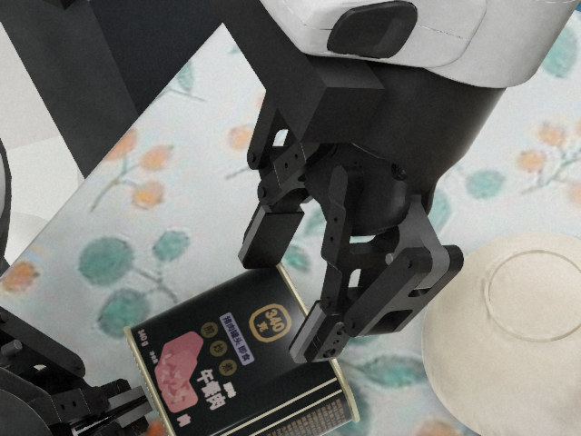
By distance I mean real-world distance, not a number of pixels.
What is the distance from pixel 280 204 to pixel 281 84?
14.3 cm

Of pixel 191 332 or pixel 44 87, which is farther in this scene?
pixel 44 87

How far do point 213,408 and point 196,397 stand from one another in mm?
11

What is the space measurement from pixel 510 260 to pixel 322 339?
11.2cm

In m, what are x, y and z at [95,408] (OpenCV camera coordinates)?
(-0.085, 0.083, 0.500)

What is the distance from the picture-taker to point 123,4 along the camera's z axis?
2.735ft

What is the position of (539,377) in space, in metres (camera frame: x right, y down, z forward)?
(0.118, 0.075, 0.539)

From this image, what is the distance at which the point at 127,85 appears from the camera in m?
0.877

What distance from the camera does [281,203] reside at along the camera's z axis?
0.544 m

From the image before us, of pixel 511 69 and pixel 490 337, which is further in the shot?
pixel 490 337

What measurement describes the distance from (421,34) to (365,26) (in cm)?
2.3

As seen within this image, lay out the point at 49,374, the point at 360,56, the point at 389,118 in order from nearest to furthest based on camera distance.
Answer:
the point at 360,56 < the point at 389,118 < the point at 49,374

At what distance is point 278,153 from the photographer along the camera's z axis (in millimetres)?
551

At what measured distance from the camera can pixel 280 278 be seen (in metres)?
0.577

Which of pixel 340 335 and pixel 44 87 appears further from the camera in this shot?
pixel 44 87

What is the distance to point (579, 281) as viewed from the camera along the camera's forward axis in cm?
55.3

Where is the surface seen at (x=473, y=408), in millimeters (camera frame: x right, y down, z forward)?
(90, 94, 561)

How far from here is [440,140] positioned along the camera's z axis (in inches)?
17.63

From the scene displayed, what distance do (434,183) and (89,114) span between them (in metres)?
0.559

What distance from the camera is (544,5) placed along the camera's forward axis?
40.5 cm

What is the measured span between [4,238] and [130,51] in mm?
602

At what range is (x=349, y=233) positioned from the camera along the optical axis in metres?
0.485

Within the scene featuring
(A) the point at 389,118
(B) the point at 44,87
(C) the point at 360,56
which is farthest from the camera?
(B) the point at 44,87
